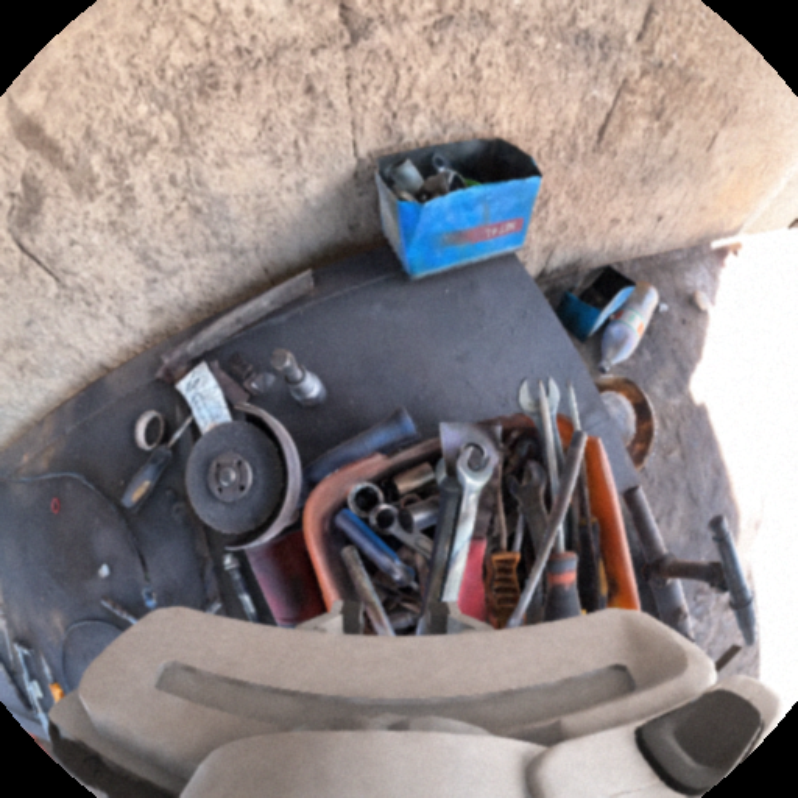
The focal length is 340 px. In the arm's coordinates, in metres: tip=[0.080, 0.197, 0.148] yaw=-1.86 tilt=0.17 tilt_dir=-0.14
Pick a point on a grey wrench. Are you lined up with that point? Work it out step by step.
Grey wrench: at (444, 508)
Going straight down, the gripper lands at: (400, 562)
Offset right in the image ~ 0.038 m
Offset up in the image ~ 0.052 m
Image right, in the arm's axes = (cos(yaw), sin(yaw)) = (cos(-1.86), sin(-1.86)) = (-0.285, -0.958)
Image up, in the arm's axes = (-sin(yaw), cos(yaw)) = (0.958, -0.285)
Move = offset right * image right + offset up * image up = 0.038 * (-0.285, -0.958) + 0.052 * (0.958, -0.285) = (0.039, -0.051) m
New position = tip + move = (0.080, 0.197) + (0.039, -0.051) = (0.119, 0.146) m
Distance to move = sqrt(0.039**2 + (-0.051)**2) = 0.064 m
Lined up (within 0.02 m)? 0.064 >= 0.02, so no
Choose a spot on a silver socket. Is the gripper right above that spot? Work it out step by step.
Silver socket: at (304, 393)
Going straight down, the gripper lands at: (400, 562)
Offset right in the image ~ -0.098 m
Offset up in the image ~ 0.164 m
Image right, in the arm's axes = (cos(yaw), sin(yaw)) = (cos(-1.86), sin(-1.86)) = (-0.285, -0.958)
Image up, in the arm's axes = (-sin(yaw), cos(yaw)) = (0.958, -0.285)
Move = offset right * image right + offset up * image up = -0.098 * (-0.285, -0.958) + 0.164 * (0.958, -0.285) = (0.185, 0.047) m
New position = tip + move = (0.080, 0.197) + (0.185, 0.047) = (0.265, 0.244) m
Distance to move = sqrt(0.185**2 + 0.047**2) = 0.191 m
Lined up (within 0.02 m)? 0.191 >= 0.02, so no
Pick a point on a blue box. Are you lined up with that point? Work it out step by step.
Blue box: at (441, 222)
Going straight down, the gripper lands at: (400, 562)
Offset right in the image ~ 0.047 m
Offset up in the image ~ 0.344 m
Image right, in the arm's axes = (cos(yaw), sin(yaw)) = (cos(-1.86), sin(-1.86)) = (-0.285, -0.958)
Image up, in the arm's axes = (-sin(yaw), cos(yaw)) = (0.958, -0.285)
Move = offset right * image right + offset up * image up = 0.047 * (-0.285, -0.958) + 0.344 * (0.958, -0.285) = (0.316, -0.143) m
New position = tip + move = (0.080, 0.197) + (0.316, -0.143) = (0.396, 0.054) m
Distance to move = sqrt(0.316**2 + (-0.143)**2) = 0.347 m
Lined up (within 0.02 m)? 0.347 >= 0.02, so no
